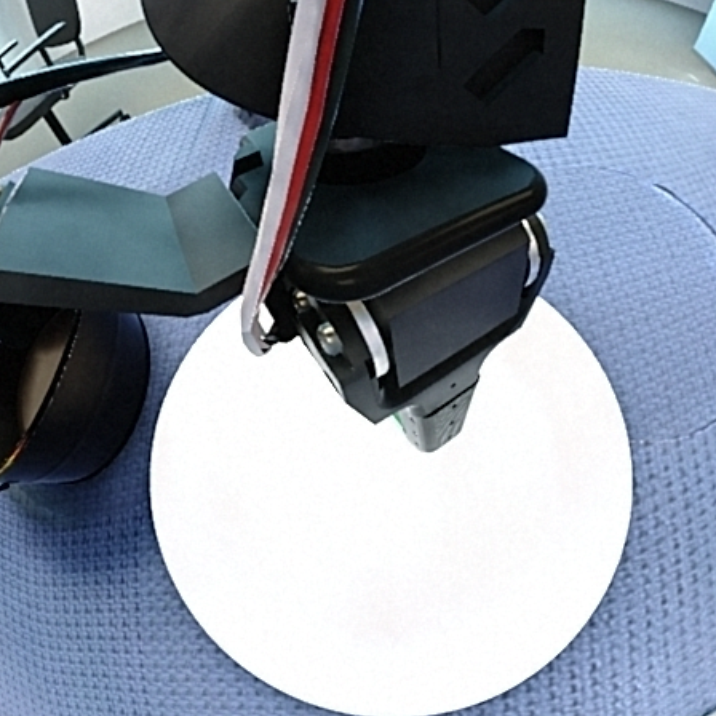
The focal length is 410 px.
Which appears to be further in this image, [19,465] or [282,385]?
[282,385]

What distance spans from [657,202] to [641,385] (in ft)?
0.532

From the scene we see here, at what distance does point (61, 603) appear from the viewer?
187 mm

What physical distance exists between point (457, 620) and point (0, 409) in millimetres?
325

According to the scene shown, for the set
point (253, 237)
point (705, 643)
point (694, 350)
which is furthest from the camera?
point (694, 350)

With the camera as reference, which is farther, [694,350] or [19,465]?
[694,350]

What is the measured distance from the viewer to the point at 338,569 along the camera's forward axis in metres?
0.184

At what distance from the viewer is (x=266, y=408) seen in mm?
219

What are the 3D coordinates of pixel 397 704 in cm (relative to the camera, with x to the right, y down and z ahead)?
(1.1, 16.1, 14.3)

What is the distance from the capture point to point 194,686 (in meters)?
0.166

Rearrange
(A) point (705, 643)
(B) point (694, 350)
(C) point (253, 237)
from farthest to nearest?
(B) point (694, 350) > (A) point (705, 643) > (C) point (253, 237)

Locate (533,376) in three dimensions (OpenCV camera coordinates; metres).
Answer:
(0.092, 0.011, 0.204)

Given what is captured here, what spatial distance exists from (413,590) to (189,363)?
0.539 ft

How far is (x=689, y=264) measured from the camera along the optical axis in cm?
22.1

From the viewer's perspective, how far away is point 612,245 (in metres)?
0.233

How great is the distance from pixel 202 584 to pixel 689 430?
281 millimetres

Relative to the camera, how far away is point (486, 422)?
0.201m

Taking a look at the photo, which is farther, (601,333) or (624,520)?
(601,333)

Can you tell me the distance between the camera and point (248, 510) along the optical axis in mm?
200

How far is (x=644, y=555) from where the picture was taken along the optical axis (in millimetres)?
164

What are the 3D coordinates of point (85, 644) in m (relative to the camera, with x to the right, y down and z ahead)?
(-0.179, 0.181, 0.177)

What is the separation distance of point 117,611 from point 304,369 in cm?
19.0

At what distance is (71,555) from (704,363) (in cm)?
42.2
